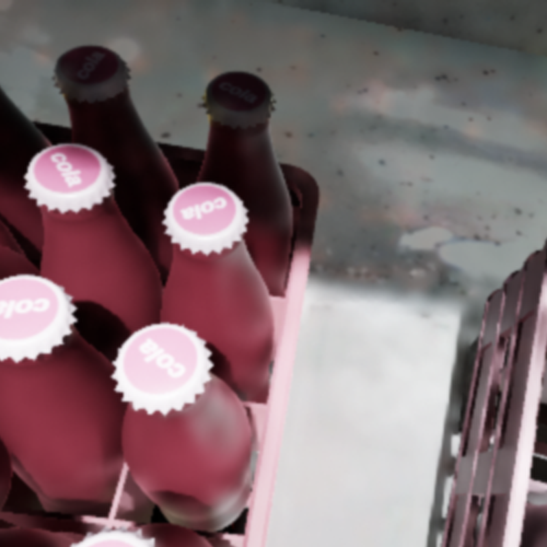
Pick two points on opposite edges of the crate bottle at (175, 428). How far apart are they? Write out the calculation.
Real size ≈ 5.0 cm
Endpoints: (121, 436), (248, 419)
Size in pixels = √((248 - 121)² + (436 - 419)²) = 128 px
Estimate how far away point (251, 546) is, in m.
0.235
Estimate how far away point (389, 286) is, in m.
0.471
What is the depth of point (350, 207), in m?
0.505
